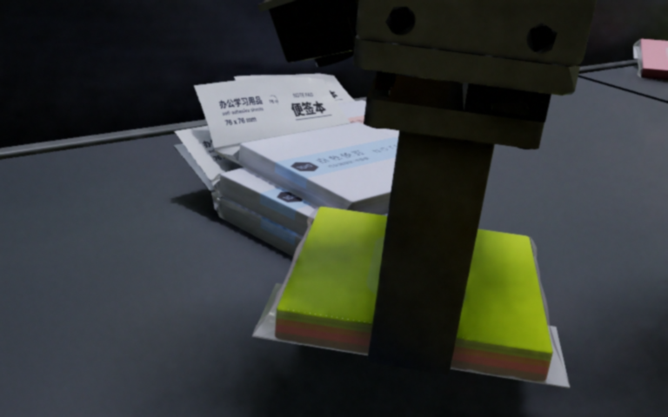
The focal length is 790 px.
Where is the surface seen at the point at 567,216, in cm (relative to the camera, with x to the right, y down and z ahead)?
(12.2, 0.4, 41.0)

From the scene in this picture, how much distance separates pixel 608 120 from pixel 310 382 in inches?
16.45

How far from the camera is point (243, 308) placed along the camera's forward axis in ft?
0.967

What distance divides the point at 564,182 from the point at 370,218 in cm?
21.2

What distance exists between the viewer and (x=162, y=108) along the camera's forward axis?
481 millimetres

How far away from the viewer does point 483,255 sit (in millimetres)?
265

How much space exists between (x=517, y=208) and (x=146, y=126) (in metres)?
0.226

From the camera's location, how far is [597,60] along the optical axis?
783 mm

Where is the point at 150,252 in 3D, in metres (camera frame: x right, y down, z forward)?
(-0.077, 0.018, 0.328)

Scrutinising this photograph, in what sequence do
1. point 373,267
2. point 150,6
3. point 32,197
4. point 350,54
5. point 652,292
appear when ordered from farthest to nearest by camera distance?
1. point 150,6
2. point 32,197
3. point 652,292
4. point 373,267
5. point 350,54

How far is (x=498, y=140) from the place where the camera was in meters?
0.165

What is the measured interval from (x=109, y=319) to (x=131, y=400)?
4.8 cm

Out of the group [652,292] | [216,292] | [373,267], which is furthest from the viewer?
[652,292]

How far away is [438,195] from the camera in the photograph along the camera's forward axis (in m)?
0.193

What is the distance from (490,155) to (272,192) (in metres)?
0.170

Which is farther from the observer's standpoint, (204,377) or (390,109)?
(204,377)

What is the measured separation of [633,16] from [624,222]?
1.514ft

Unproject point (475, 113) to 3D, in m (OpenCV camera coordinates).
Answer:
(0.029, -0.020, 0.164)

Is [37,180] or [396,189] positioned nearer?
[396,189]

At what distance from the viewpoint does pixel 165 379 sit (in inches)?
9.89

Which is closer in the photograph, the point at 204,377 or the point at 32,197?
the point at 204,377

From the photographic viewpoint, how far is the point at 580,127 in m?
0.569

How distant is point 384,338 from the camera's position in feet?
0.698
